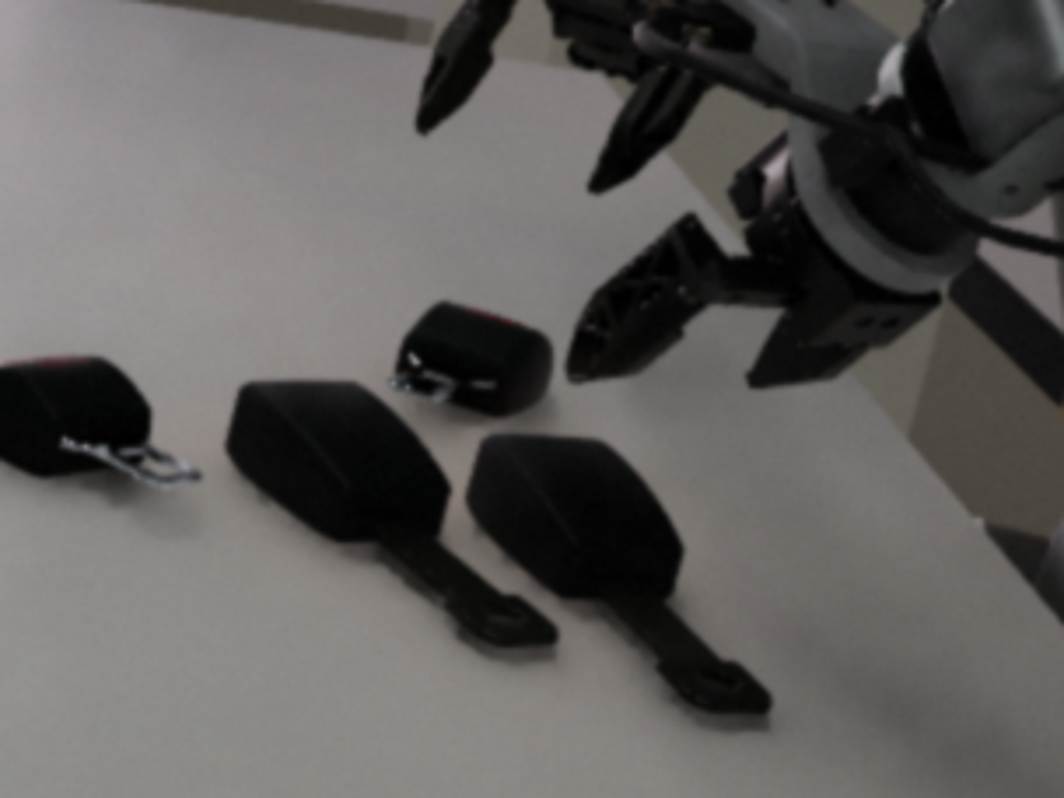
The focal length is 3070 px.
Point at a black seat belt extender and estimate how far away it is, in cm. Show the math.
Location: (491, 365)
Opposite edges: (461, 405), (490, 315)
Size in pixels = sqrt((490 - 461)^2 + (405 - 315)^2) = 95 px
Real size: about 3.8 cm
Depth = focal length * real size / size in pixels = 3070 * 3.8 / 95 = 122.8 cm
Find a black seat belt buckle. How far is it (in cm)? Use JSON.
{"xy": [603, 502], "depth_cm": 101.8}
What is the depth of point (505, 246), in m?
1.41
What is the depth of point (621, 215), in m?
1.51
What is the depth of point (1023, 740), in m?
0.97
